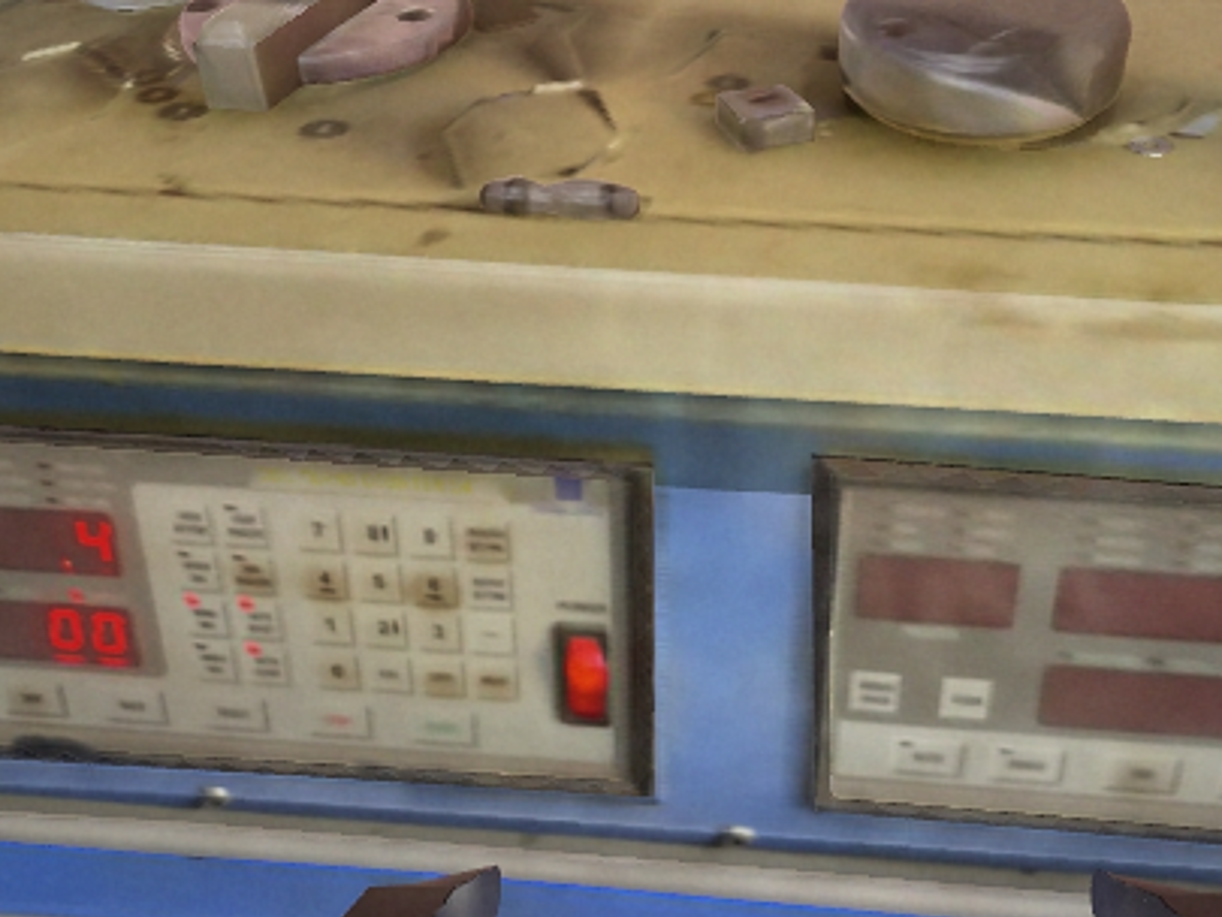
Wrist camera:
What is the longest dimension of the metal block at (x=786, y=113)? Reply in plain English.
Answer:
It's 24 millimetres long.
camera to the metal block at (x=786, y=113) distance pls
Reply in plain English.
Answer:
That's 327 millimetres.
